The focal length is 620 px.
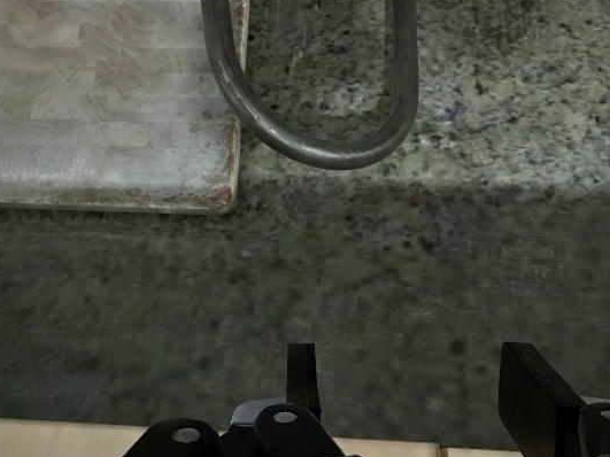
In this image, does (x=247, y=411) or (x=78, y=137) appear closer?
(x=247, y=411)

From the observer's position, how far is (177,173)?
58.8cm

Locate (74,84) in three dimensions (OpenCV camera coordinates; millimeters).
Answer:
(-228, -143, 610)

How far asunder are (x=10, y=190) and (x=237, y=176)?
21.8 centimetres

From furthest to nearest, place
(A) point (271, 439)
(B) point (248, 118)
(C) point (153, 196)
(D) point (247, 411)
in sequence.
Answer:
1. (C) point (153, 196)
2. (B) point (248, 118)
3. (D) point (247, 411)
4. (A) point (271, 439)

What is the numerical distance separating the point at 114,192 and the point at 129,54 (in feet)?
0.461

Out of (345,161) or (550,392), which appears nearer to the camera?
(550,392)

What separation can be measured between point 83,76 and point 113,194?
12.6 cm

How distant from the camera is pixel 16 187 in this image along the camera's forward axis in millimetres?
594

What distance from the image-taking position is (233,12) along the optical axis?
616mm

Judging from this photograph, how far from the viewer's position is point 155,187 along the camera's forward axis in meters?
0.587

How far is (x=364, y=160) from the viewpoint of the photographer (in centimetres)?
53.6

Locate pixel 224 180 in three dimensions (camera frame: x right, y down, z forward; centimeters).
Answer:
(-7.6, -4.5, 58.5)

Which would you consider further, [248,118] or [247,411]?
[248,118]

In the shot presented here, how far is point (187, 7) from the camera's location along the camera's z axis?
619mm

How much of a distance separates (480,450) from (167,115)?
1.488ft

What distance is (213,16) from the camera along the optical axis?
508mm

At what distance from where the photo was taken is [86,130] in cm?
60.1

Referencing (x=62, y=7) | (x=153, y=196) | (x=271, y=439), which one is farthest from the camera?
(x=62, y=7)

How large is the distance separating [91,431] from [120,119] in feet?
1.332

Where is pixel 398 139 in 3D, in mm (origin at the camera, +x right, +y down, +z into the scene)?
(84, -80, 559)

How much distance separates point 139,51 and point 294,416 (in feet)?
1.844

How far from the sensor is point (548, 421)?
133mm
